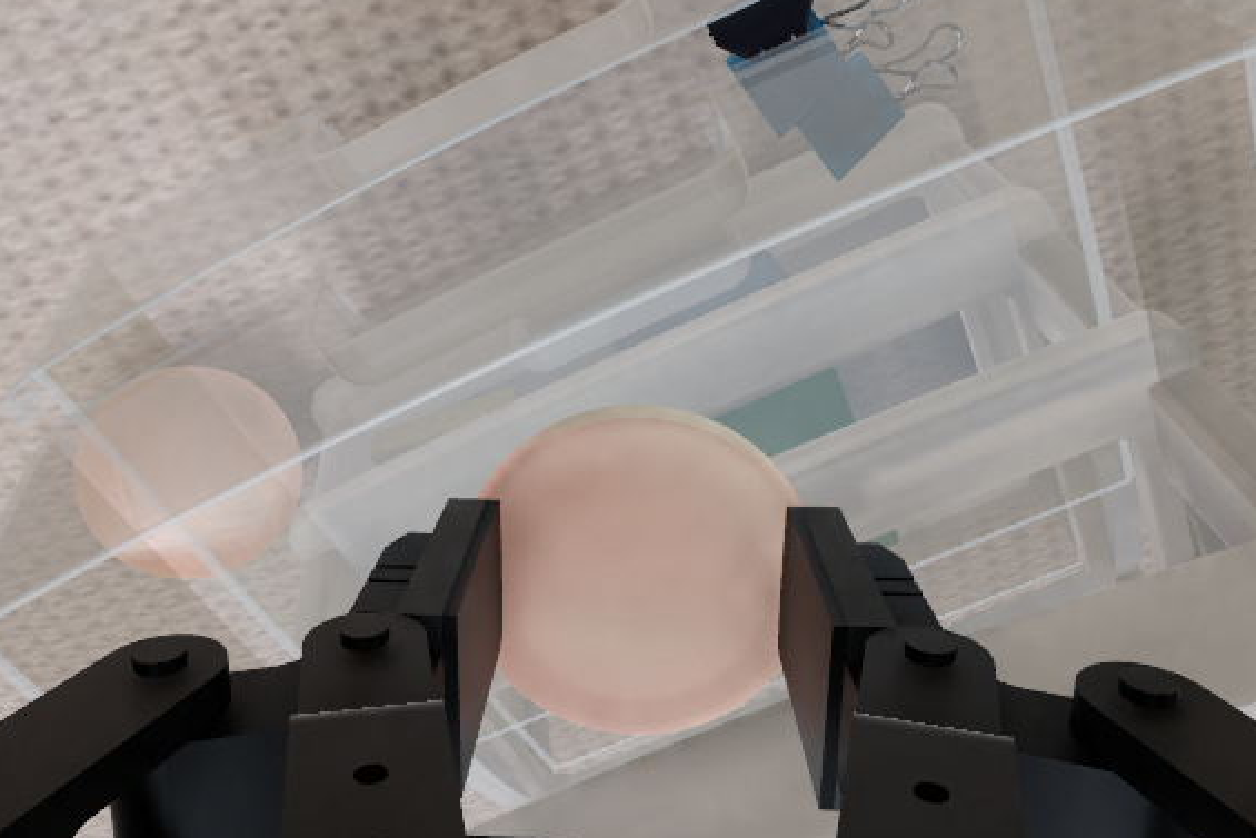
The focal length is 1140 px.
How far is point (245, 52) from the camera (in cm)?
29.8
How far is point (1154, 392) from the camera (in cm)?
22.1
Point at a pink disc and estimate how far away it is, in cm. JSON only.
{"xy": [585, 581], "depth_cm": 15.6}
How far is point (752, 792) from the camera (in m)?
0.177
